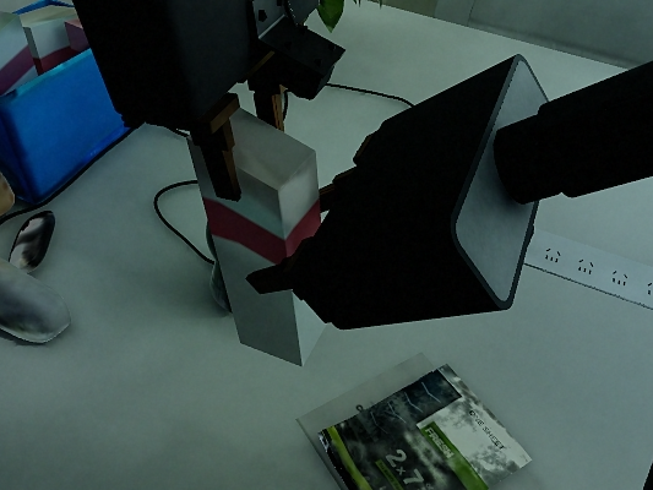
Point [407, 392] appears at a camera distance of 59 centimeters.
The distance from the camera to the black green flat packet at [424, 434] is 56 centimeters.
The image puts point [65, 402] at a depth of 58 centimeters.
